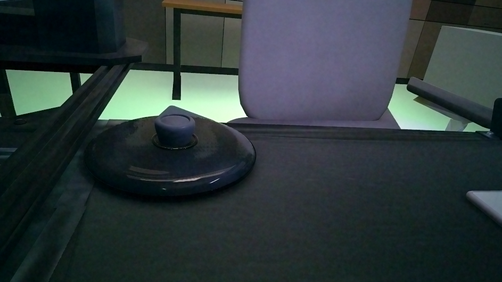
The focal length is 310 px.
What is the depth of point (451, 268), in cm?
15.3
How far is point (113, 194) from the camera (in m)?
0.18
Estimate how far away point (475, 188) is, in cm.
22.7
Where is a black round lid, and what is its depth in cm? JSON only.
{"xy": [159, 142], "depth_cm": 21.4}
